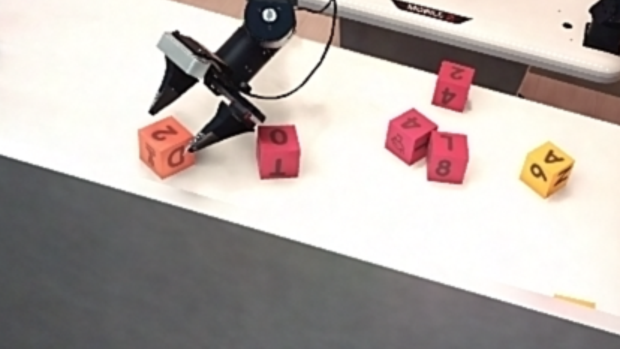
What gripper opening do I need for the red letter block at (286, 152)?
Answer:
60 mm
